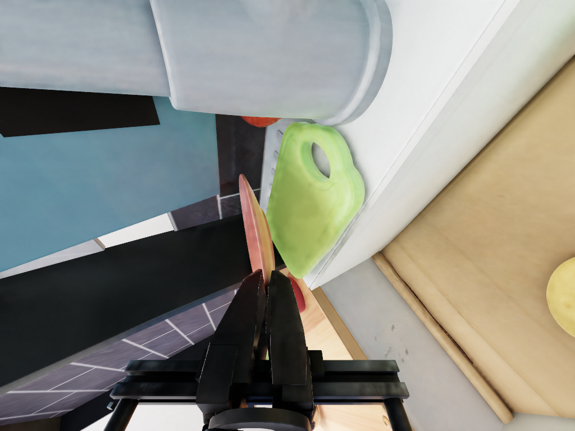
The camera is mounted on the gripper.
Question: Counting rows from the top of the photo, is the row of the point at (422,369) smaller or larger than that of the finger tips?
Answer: The row number is larger for the point at (422,369).

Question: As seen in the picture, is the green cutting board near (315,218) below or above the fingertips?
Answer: In the picture, the green cutting board near (315,218) is above the fingertips.

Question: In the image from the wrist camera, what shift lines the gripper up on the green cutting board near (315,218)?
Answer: Jog 0.028 meters to the right and 0.022 meters up.

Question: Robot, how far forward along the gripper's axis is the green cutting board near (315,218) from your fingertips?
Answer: It's 0.034 meters.

